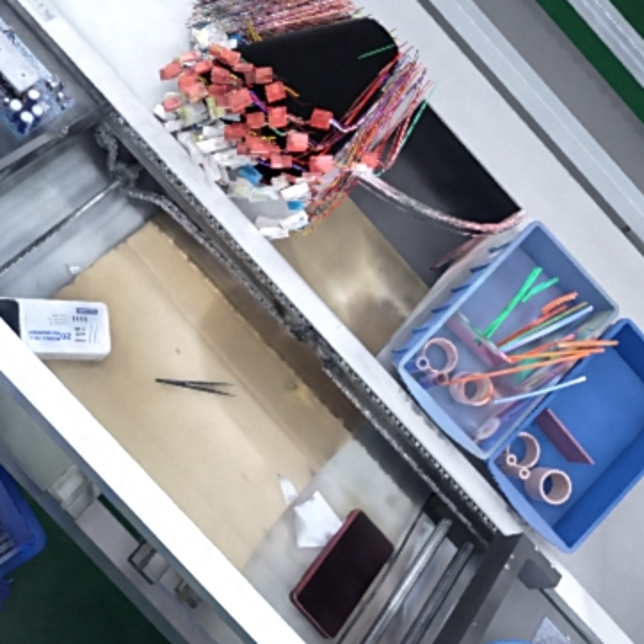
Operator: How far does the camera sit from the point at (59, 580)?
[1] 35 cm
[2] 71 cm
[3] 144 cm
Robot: 3
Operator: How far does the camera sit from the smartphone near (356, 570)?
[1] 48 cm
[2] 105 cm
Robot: 2
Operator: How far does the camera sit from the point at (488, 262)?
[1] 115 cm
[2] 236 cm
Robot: 1
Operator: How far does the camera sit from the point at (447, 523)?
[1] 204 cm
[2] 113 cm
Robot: 2
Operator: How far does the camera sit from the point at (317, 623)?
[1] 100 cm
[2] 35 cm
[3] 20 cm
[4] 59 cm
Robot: 1
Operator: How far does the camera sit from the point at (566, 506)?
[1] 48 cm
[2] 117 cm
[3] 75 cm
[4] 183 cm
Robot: 2
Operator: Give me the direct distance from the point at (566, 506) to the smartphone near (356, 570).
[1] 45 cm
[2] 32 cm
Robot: 2
